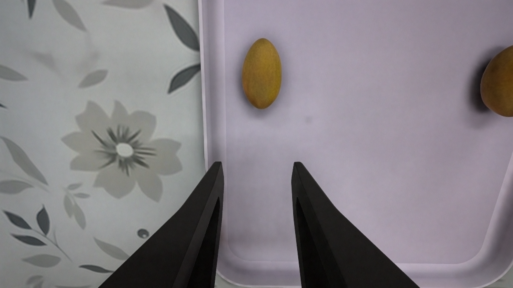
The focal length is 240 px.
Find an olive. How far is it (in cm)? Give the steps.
Location: (262, 59)
Endpoints: (261, 38), (261, 109)
Apparent span = 109 - 38 = 71 px
True span ≈ 3.8 cm
Distance = focal length * true span / apparent span = 240 * 3.8 / 71 = 12.8 cm
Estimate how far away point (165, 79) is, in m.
0.15
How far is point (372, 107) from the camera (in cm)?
15.2
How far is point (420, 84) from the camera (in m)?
0.15
